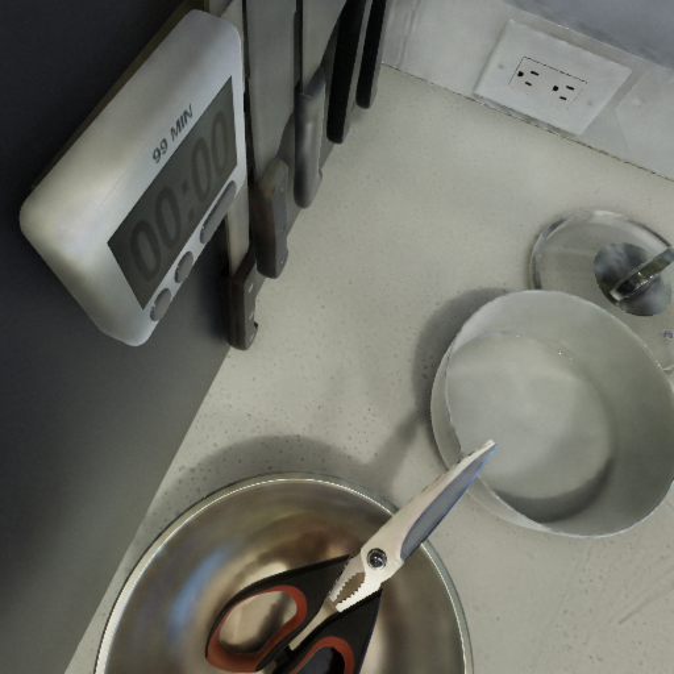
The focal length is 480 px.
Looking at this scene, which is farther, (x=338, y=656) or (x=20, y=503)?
(x=338, y=656)

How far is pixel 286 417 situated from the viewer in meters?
0.375

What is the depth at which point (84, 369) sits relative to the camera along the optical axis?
170mm

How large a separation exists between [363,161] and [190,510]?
1.188 ft

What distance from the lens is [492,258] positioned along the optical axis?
46.0 cm

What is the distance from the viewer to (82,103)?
117 mm

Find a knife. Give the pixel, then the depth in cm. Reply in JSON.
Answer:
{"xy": [344, 51], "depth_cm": 30.6}

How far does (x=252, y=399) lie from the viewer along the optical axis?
376 millimetres

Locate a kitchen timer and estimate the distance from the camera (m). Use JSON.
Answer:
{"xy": [145, 153], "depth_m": 0.105}

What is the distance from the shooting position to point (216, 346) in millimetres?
344

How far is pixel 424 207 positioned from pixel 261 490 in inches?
12.30

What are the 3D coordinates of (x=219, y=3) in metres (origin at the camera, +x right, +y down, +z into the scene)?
(-0.034, -0.096, 0.138)

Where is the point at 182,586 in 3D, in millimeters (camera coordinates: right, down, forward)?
(-97, 156, 302)

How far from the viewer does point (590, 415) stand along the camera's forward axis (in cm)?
40.4

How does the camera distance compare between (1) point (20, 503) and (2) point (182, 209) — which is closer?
(2) point (182, 209)

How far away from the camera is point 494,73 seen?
495 millimetres

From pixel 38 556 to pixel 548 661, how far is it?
0.334 meters

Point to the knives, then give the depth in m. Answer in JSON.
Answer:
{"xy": [237, 219], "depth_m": 0.235}

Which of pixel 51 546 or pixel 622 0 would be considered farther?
pixel 622 0

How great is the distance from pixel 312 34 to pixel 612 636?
1.429ft
